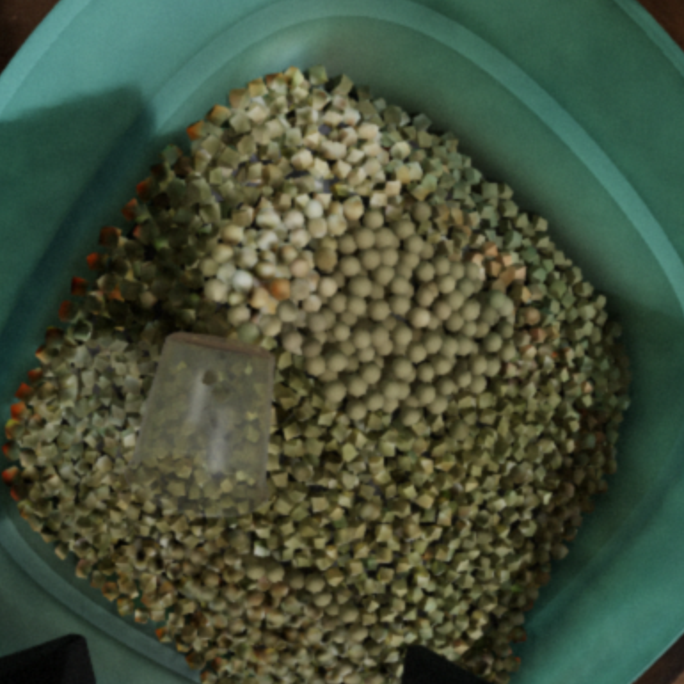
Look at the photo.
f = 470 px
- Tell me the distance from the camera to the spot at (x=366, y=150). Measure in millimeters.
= 154
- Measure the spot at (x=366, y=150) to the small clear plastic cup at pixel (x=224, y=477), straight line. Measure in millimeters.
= 115
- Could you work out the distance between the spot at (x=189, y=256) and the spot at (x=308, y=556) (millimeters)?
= 111
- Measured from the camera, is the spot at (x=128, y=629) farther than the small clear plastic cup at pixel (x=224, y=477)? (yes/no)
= yes
